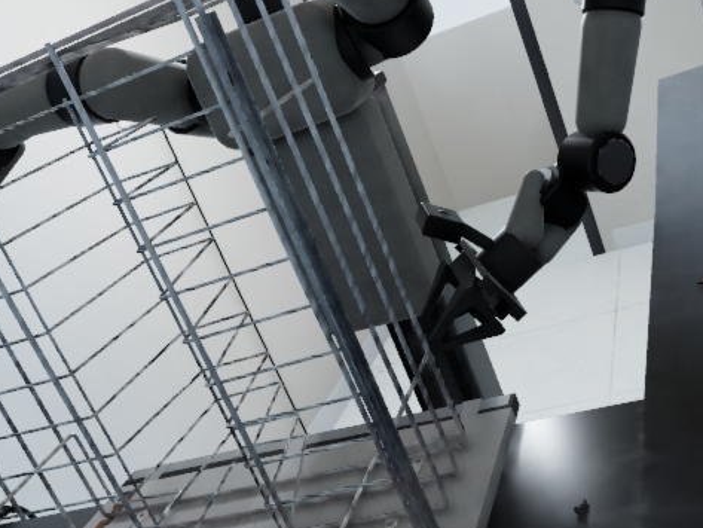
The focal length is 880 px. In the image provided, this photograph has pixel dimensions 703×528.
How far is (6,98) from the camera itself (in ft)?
3.737

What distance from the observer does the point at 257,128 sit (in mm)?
655

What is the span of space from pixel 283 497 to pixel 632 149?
20.55 inches

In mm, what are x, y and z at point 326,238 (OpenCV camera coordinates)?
(-31, -32, 1130)

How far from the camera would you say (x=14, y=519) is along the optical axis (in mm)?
1899

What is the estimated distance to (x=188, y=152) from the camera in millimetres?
2801

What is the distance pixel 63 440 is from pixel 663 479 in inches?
26.65

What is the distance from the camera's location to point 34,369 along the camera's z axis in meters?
2.050

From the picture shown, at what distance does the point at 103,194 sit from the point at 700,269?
5.621 ft

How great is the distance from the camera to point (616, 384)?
264.6 centimetres

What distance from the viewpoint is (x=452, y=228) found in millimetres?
865

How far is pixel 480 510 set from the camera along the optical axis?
0.787 metres

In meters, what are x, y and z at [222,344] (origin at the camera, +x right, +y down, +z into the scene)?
(-0.388, 0.243, 2.706)

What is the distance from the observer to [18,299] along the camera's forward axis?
2.061 m

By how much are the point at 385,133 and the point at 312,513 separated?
479mm

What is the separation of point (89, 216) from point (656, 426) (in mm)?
1811

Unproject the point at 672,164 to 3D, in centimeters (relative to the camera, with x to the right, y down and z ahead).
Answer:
(58.1, -18.1, 156.4)
